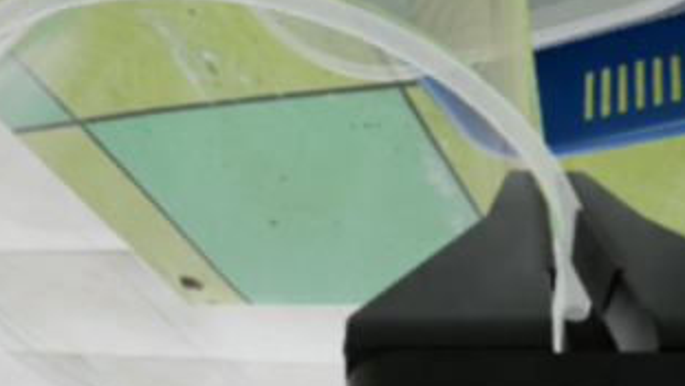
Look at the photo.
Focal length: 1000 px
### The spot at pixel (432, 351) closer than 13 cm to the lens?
yes

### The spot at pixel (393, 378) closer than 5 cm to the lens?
no

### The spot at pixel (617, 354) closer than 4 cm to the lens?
no

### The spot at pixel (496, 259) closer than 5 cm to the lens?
no

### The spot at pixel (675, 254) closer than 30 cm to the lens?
yes

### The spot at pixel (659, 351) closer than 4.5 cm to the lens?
no

